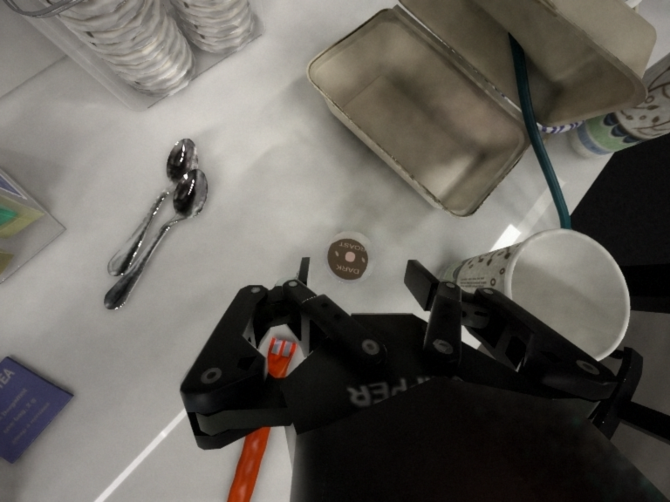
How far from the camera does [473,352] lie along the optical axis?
0.266ft

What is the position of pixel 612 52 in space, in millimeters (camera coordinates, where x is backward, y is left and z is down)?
(-116, -153, -109)

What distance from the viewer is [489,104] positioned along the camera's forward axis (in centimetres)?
24.8

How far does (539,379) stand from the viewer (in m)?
0.075

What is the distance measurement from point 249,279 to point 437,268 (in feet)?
0.718

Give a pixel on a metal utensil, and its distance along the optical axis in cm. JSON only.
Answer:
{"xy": [196, 189], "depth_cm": 23.4}

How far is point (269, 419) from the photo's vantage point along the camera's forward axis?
0.215ft

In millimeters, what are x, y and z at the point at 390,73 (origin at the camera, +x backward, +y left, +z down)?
(-284, -75, -241)

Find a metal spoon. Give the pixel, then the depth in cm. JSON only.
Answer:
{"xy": [119, 262], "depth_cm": 22.0}

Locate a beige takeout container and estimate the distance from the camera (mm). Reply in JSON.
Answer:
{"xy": [434, 140], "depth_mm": 275}

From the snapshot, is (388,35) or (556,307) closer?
(556,307)

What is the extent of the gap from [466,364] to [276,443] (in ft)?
0.760

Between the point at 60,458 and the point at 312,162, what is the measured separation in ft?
1.260

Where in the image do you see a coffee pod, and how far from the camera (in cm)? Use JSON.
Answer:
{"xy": [357, 265], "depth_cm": 19.9}

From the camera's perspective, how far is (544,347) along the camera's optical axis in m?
0.079

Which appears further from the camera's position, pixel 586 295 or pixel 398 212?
pixel 398 212

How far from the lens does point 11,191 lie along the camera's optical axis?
7.87 inches

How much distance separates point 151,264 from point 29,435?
18.0 centimetres

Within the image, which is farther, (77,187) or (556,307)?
(77,187)

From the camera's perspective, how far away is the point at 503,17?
0.618 feet

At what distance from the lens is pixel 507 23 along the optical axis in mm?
190
